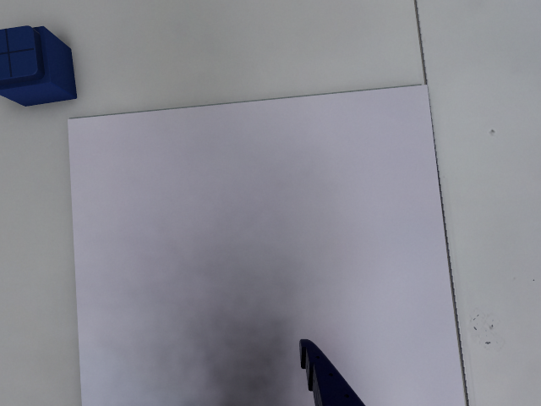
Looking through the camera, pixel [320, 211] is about 15.5 centimeters away.
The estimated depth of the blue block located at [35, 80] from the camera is 14.1 centimeters.
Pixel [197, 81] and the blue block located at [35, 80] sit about 8.1 centimeters from each other.
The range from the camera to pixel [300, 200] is 15.5 centimeters.
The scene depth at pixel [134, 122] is 15.7 centimeters.
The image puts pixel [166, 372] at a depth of 15.0 centimeters.
